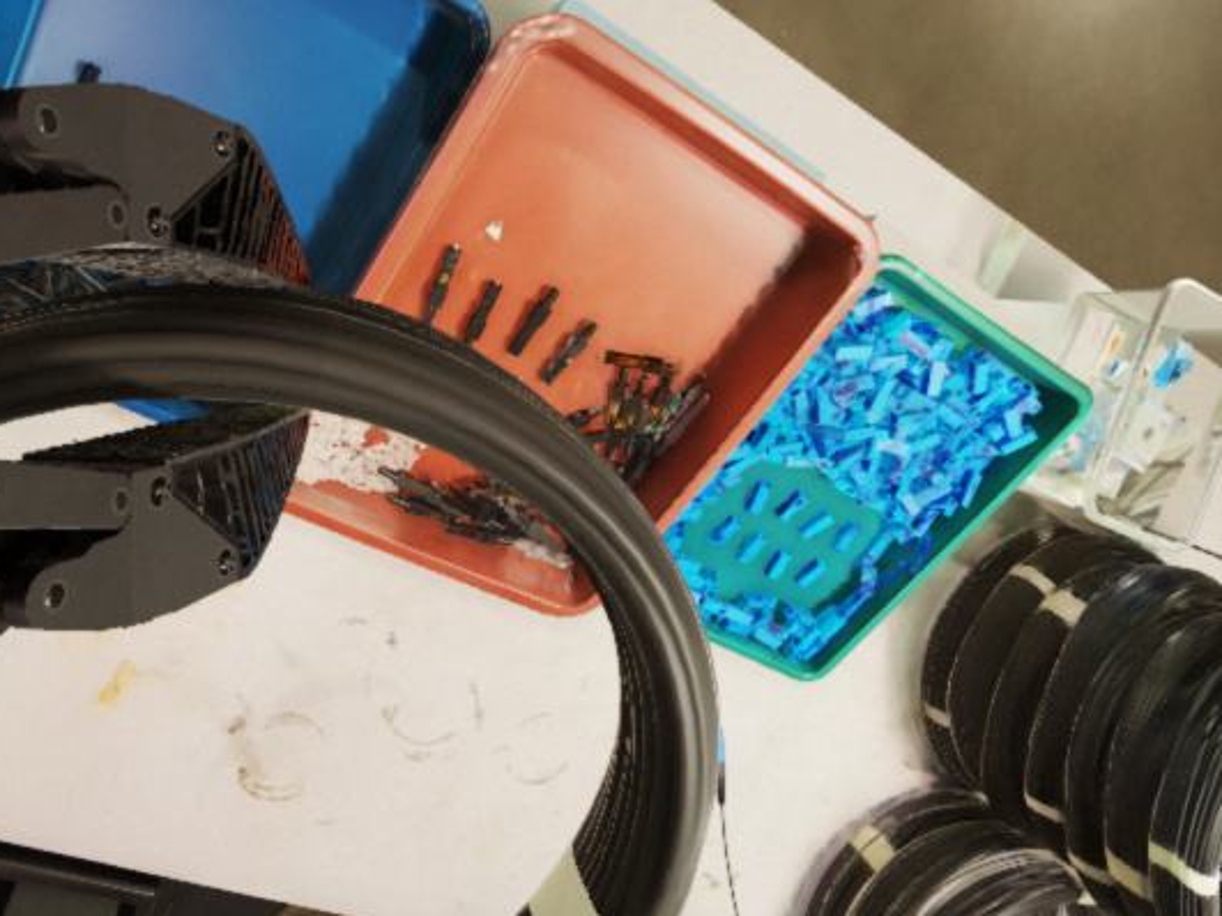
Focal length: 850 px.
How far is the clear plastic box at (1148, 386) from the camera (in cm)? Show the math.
Real size ≈ 18.3 cm
Opposite edges: (1095, 522), (1191, 278)
Size in the image = sqrt((1191 - 1095)^2 + (522 - 278)^2) = 262 px
Depth = focal length * real size / size in the image = 850 * 18.3 / 262 = 59.4 cm
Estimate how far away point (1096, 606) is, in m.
0.661
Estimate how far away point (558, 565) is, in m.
0.645
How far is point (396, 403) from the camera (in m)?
0.169
